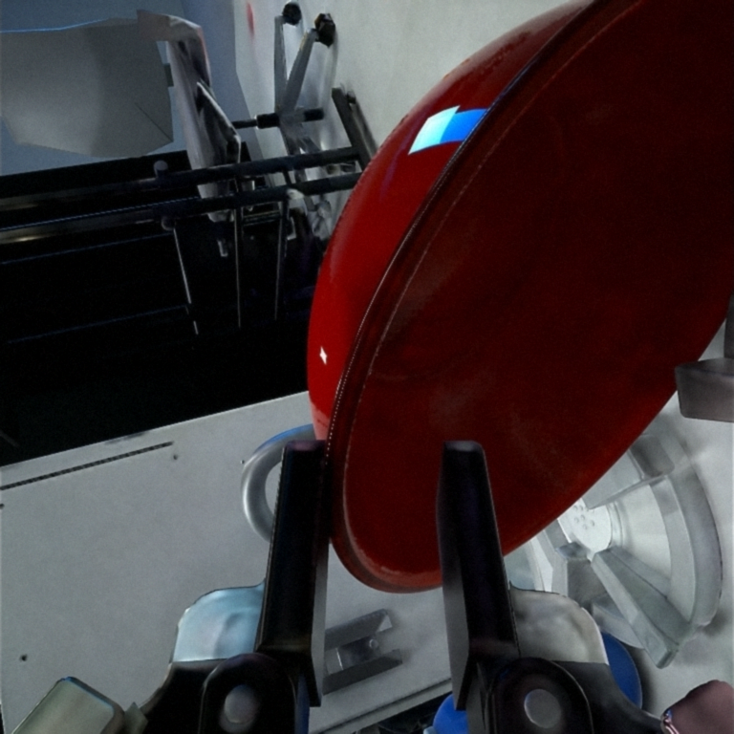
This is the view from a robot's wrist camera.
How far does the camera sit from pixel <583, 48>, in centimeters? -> Approximately 8.4 centimeters.
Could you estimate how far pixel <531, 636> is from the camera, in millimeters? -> The depth is 82 millimeters.
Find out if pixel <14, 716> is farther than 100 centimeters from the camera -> no
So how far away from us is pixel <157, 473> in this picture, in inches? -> Roughly 22.0 inches from the viewpoint.
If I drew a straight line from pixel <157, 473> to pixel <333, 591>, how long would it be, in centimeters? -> Around 19.2 centimeters.
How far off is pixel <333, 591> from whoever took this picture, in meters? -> Pixel <333, 591> sits about 0.549 meters away.
